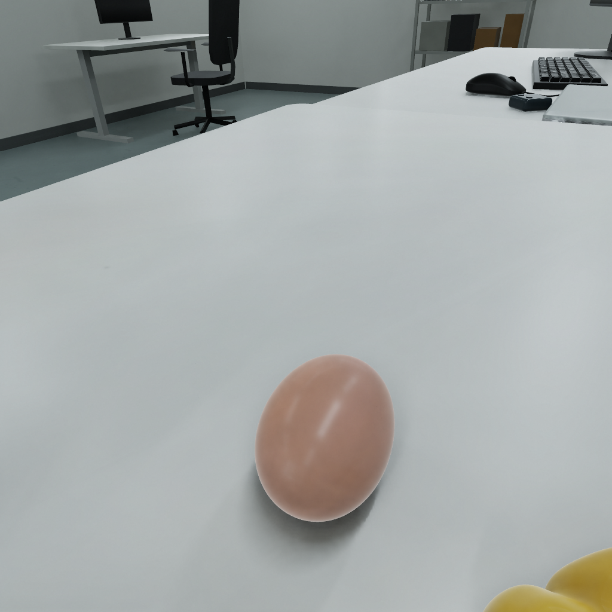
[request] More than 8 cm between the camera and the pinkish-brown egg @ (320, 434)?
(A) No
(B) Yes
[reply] B
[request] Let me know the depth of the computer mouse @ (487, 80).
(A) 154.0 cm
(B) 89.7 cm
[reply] B
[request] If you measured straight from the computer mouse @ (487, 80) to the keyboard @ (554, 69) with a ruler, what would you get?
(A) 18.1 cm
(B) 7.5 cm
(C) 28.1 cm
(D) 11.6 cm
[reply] C
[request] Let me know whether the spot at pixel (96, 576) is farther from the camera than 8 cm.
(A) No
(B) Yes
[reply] B
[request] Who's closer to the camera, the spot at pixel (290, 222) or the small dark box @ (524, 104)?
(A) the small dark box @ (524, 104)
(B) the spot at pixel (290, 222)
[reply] B
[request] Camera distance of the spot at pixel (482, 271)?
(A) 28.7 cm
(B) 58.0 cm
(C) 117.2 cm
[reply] A
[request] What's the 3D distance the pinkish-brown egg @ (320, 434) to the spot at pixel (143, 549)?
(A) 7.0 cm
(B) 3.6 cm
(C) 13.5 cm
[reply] A
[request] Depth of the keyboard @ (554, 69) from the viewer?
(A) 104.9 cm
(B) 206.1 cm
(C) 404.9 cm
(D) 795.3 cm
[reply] A
